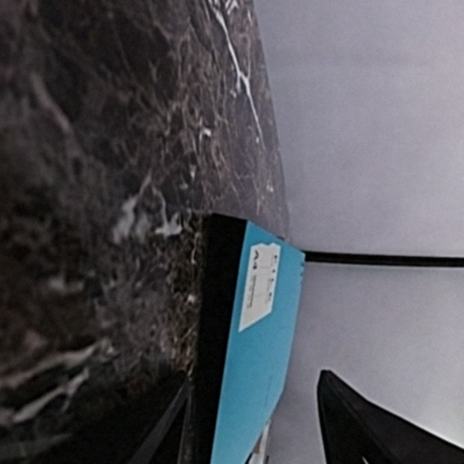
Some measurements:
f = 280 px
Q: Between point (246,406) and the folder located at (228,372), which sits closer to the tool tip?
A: the folder located at (228,372)
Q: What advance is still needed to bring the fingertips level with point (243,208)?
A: 12.2 centimetres
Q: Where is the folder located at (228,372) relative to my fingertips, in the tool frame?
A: 1.4 centimetres to the left / 1.5 centimetres down / 2.2 centimetres forward
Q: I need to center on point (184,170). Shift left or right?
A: left
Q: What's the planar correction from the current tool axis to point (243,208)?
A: 0.8 centimetres to the left / 5.6 centimetres up
